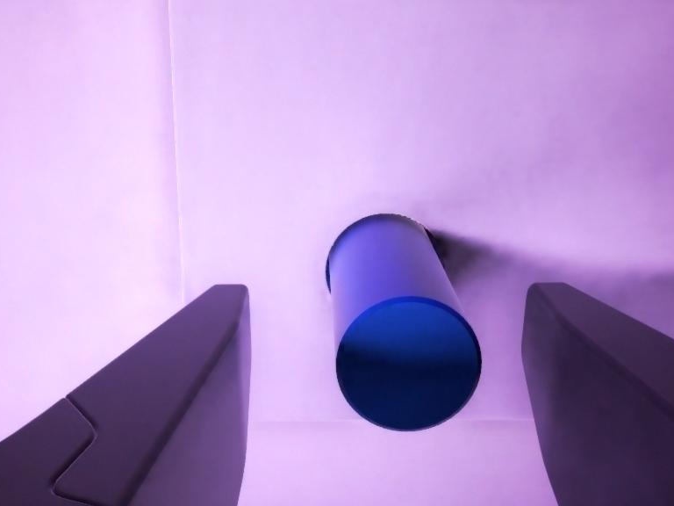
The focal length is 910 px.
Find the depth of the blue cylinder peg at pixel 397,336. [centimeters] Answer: Around 9.8 cm.
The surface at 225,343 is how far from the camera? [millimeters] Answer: Depth: 87 mm.
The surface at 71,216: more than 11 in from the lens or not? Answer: Nope.
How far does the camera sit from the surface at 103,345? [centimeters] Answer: Around 15.0 cm.
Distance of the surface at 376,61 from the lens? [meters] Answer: 0.126 m.
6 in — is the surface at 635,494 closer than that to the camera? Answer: Yep.
